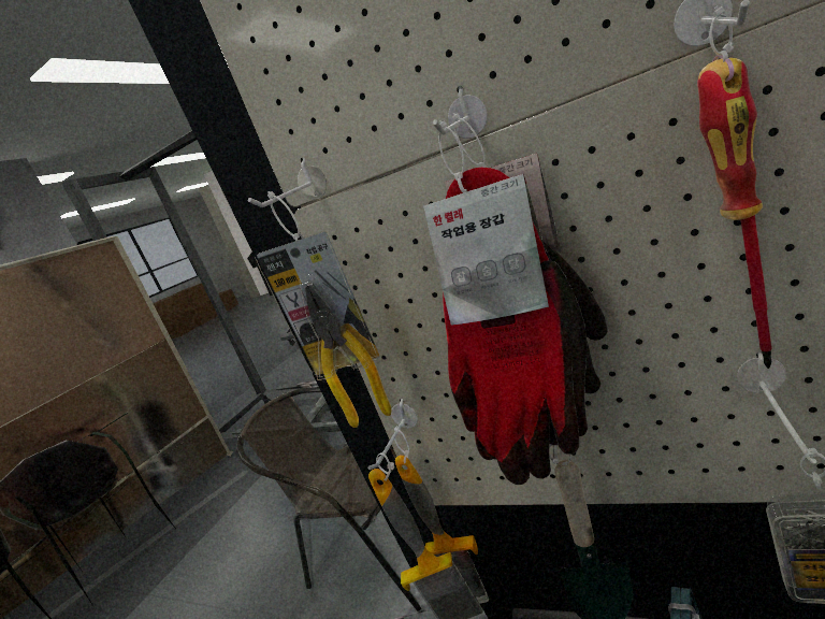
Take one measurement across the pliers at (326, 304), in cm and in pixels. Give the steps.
True size: about 6.9 cm
Edges: (289, 323), (352, 292)
Size in the image = sqrt((352 - 289)^2 + (323 - 292)^2) = 70 px
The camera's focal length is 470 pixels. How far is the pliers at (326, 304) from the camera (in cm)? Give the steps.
Depth = focal length * true size / size in the image = 470 * 6.9 / 70 = 46.3 cm
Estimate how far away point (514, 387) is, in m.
0.364
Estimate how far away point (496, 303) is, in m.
0.342
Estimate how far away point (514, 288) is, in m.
0.335
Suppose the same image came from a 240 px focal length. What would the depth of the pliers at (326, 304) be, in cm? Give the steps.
Depth = focal length * true size / size in the image = 240 * 6.9 / 70 = 23.7 cm
